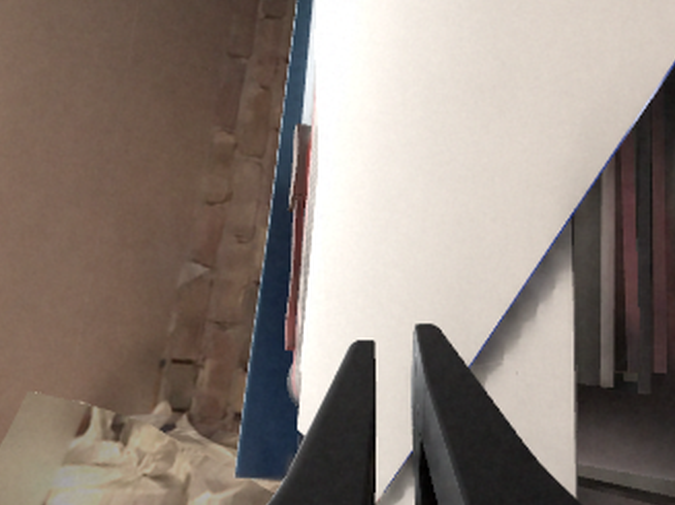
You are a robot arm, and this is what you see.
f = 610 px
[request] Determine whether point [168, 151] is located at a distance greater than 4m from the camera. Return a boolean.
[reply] False
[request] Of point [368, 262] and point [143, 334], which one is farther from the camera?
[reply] point [143, 334]
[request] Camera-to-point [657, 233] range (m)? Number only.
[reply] 0.12
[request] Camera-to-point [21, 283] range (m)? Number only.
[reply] 1.62
